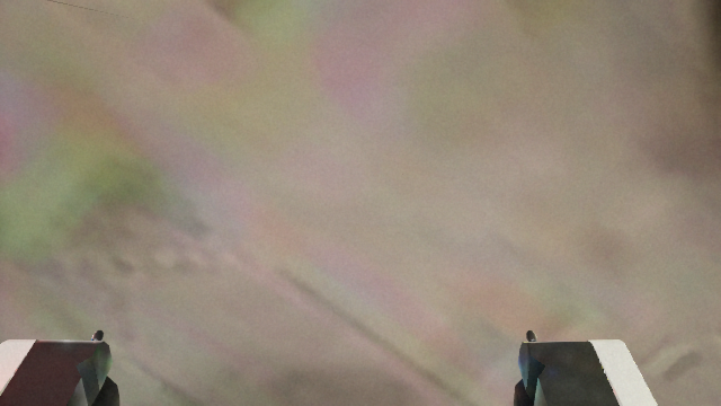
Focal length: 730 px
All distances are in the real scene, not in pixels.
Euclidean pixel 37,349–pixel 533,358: 71 millimetres
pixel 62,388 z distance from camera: 98 millimetres
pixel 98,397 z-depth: 110 millimetres
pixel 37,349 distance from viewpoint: 105 millimetres
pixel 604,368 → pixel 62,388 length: 74 millimetres
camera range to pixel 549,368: 101 millimetres
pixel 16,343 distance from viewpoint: 106 millimetres
